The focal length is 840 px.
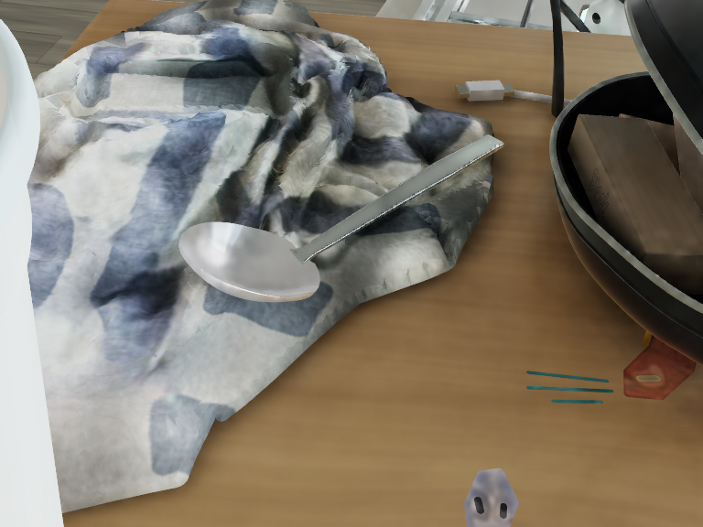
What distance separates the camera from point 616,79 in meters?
0.337

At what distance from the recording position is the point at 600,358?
9.97 inches

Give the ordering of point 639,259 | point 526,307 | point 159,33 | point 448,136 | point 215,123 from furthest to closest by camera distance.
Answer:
1. point 159,33
2. point 448,136
3. point 215,123
4. point 526,307
5. point 639,259

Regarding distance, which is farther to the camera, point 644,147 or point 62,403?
point 644,147

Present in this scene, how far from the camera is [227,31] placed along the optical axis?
0.370m

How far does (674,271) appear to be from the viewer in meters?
0.238

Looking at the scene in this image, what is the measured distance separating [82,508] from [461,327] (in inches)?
4.77

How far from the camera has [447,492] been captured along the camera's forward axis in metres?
0.214

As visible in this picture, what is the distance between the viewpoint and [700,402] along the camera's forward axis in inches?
9.50

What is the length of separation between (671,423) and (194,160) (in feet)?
0.573

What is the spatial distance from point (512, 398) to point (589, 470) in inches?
1.17

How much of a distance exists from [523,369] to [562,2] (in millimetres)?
243

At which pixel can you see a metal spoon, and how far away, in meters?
(279, 274), 0.250 meters

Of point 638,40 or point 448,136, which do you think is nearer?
point 638,40

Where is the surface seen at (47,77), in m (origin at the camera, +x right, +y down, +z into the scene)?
(-0.120, -0.073, 0.331)

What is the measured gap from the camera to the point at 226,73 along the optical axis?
34.5 cm

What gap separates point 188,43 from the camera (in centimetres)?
35.9

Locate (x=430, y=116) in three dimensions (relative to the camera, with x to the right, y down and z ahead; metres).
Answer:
(0.032, -0.060, 0.346)

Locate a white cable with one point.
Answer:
(482, 87)
